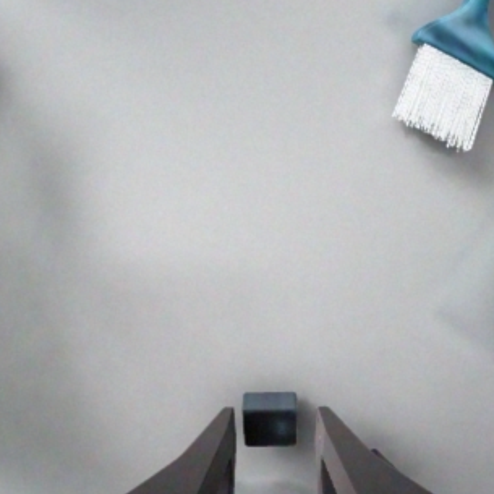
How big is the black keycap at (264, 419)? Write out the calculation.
True span ≈ 1.6 cm
Edges: (242, 419), (297, 419)
Span in pixels = 297 - 242 = 55 px
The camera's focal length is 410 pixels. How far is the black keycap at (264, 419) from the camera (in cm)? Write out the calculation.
Distance = focal length × true span / span in pixels = 410 × 1.6 / 55 = 11.9 cm
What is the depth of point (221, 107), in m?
0.089
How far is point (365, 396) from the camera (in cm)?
11.9
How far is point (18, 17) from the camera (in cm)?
7.9
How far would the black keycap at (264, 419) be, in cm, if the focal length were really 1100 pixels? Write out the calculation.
Distance = focal length × true span / span in pixels = 1100 × 1.6 / 55 = 32.0 cm
